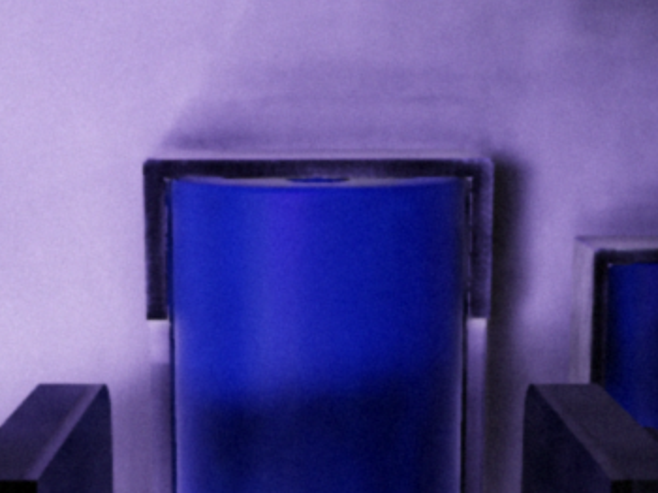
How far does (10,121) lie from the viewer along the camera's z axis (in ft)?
0.559

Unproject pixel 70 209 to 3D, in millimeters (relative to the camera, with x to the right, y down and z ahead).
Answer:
(-33, -5, 172)

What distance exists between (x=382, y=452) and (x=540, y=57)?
5.7 cm

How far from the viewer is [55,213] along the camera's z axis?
0.564ft

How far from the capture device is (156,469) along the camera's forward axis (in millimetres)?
159

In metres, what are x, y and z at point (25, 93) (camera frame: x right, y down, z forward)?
(-0.038, -0.019, 0.170)

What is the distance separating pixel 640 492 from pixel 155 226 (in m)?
0.067

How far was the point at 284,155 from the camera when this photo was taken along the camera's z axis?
0.159m

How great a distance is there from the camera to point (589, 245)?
0.165m

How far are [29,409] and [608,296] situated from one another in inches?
2.89

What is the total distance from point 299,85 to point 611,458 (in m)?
0.075

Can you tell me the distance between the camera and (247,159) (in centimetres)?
15.2

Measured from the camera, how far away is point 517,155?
17.2 cm

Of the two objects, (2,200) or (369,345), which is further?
(2,200)

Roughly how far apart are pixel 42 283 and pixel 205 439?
0.038 metres

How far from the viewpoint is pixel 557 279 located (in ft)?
0.572

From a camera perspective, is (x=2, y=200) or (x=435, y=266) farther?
(x=2, y=200)

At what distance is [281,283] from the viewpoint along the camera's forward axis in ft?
0.460

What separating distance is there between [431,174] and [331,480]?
0.036 metres

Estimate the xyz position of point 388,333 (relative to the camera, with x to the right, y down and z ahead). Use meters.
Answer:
(0.006, 0.009, 0.142)
